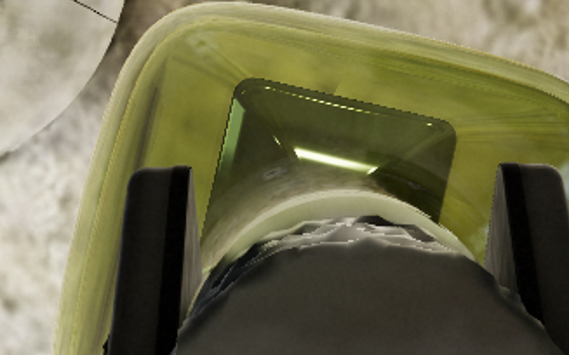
* **the spot at [482, 294]-to-spot at [32, 288] depth gap:** 310 mm
* **distance from the spot at [347, 286] to the spot at [159, 286]:** 35 mm
* **closer to viewer the spot at [547, 291] vs the spot at [374, 324]:** The spot at [374, 324]
* **the spot at [347, 286] depth:** 84 mm
* **the spot at [312, 260] z distance from camera:** 84 mm
